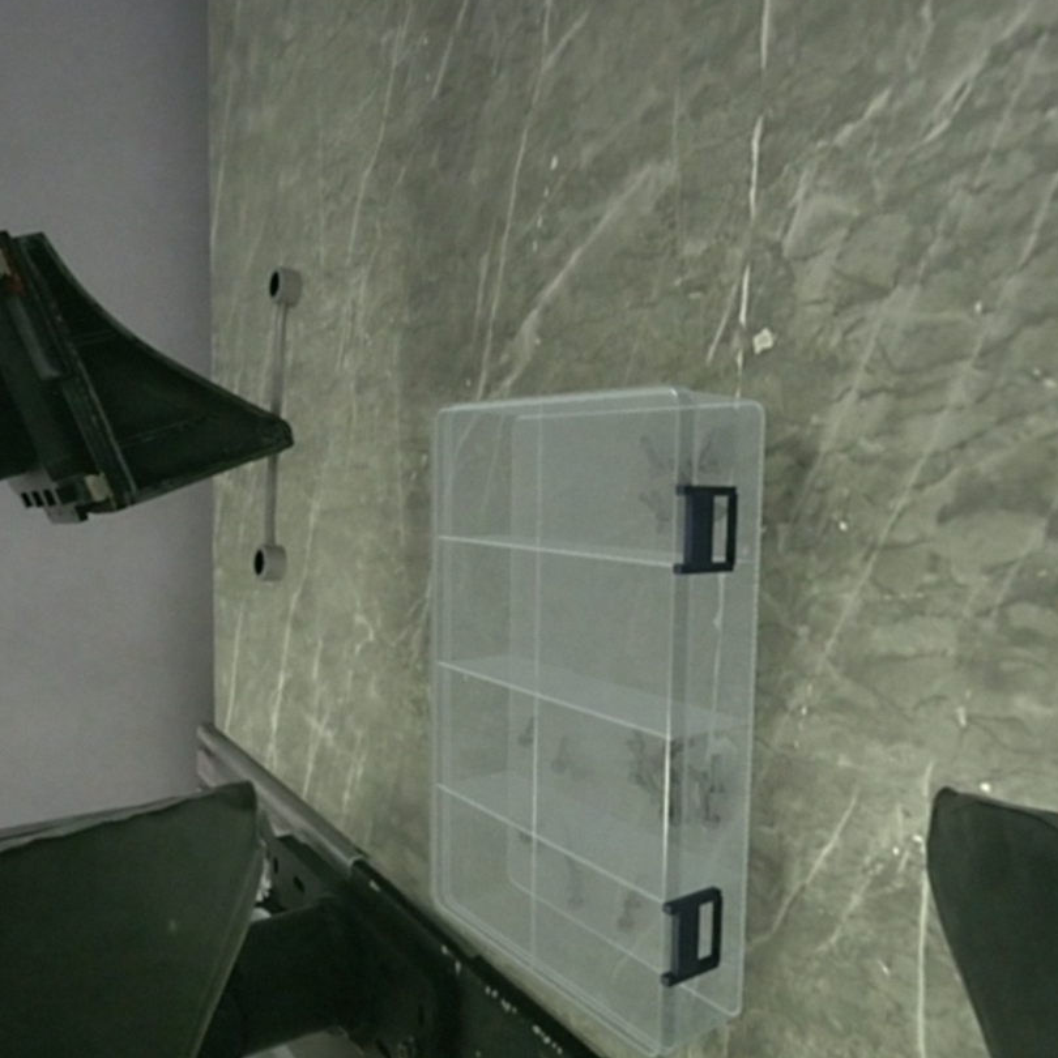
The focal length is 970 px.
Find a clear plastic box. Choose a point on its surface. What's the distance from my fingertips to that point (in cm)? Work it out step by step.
Where the fingertips would meet: at (590, 775), depth: about 12.2 cm
Clear plastic box: at (557, 830), depth: about 31.1 cm
Forward = object depth - fingertip depth = 31.1 - 12.2 = 18.9 cm
Right of the fingertips: about -1.4 cm
Down from the fingertips: about 5.4 cm
Straight-line distance = sqrt(forward^2 + right^2 + down^2) = sqrt(18.9^2 + (-1.4)^2 + 5.4^2) = 19.7 cm
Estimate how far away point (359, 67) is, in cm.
47.3
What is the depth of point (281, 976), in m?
0.466
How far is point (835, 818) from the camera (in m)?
0.270
